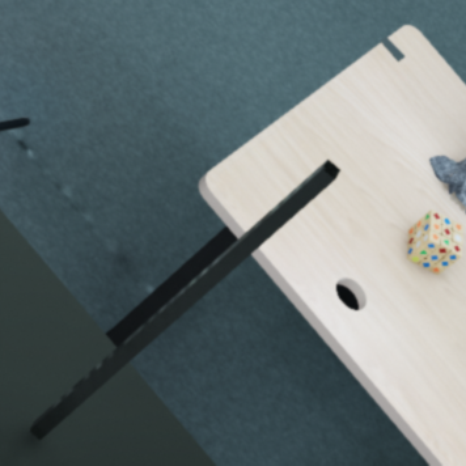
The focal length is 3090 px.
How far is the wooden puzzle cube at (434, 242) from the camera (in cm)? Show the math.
Physical size ≈ 7.8 cm
Opposite edges: (422, 267), (447, 217)
Size in the image = √((447 − 422)² + (267 − 217)²) = 56 px
Distance = focal length × physical size / size in the image = 3090 × 7.8 / 56 = 430.4 cm
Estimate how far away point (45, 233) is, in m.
4.905
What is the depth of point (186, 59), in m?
5.347
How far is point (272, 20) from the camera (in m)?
5.552
